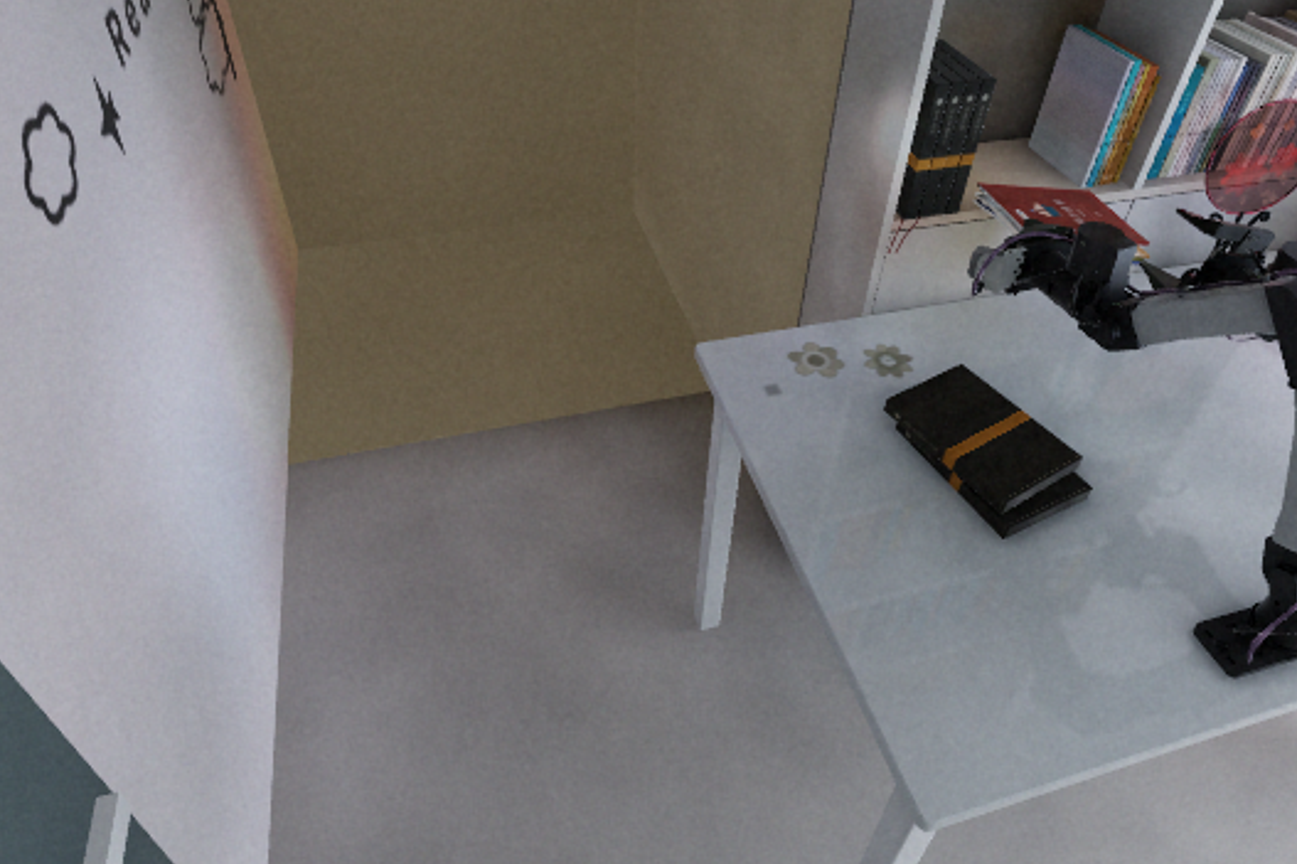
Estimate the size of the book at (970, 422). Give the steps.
Physical span ~ 23.1 cm
Edges: (923, 381), (1043, 487)
Span in pixels = sqrt((1043 - 923)**2 + (487 - 381)**2) = 160 px
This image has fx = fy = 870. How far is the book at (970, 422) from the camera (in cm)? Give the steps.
Depth = focal length * physical span / span in pixels = 870 * 23.1 / 160 = 125.6 cm
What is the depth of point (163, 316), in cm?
139.7
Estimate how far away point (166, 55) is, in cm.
165.4
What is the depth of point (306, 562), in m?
1.944
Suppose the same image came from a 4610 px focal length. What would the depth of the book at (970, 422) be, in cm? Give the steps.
Depth = focal length * physical span / span in pixels = 4610 * 23.1 / 160 = 665.6 cm
